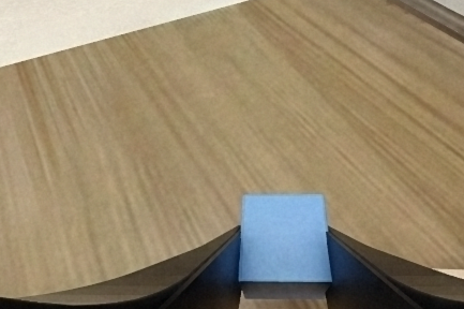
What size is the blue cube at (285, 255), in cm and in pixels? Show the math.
Actual size ≈ 3.8 cm
Endpoints: (285, 194), (285, 299)
Apparent size = 299 - 194 = 105 px
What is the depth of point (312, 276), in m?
0.091
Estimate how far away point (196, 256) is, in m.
0.064
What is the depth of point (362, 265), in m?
0.061
